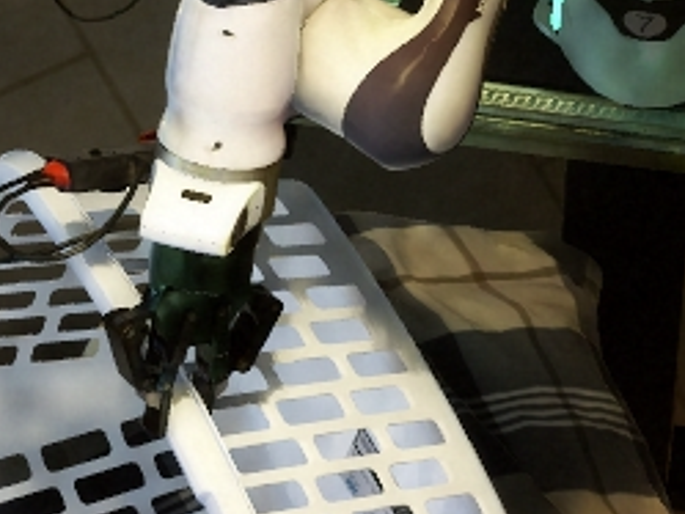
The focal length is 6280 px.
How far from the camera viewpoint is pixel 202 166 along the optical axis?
4.28 meters

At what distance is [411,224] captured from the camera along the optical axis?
513.2 centimetres

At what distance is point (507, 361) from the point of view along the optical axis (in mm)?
5003

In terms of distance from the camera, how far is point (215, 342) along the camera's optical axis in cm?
438.0

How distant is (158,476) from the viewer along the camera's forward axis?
190.32 inches

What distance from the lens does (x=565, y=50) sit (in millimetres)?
4983

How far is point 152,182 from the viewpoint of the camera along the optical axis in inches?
169.38

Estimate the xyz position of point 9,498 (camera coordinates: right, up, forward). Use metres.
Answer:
(-0.255, -0.185, 4.800)

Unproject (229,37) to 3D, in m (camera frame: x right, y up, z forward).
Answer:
(-0.076, 0.148, 4.237)

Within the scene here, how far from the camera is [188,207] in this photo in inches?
167.86

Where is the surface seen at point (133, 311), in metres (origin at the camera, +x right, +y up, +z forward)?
(-0.145, -0.038, 4.347)

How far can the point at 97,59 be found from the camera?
5.88 m

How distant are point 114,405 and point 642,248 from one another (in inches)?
21.35
